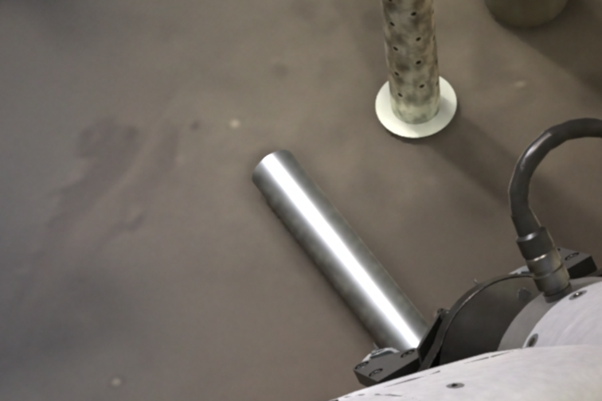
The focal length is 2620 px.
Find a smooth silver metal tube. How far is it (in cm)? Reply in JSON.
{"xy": [385, 297], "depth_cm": 112.9}
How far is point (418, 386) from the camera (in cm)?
75.9
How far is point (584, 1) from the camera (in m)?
1.23
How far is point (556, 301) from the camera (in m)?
0.92
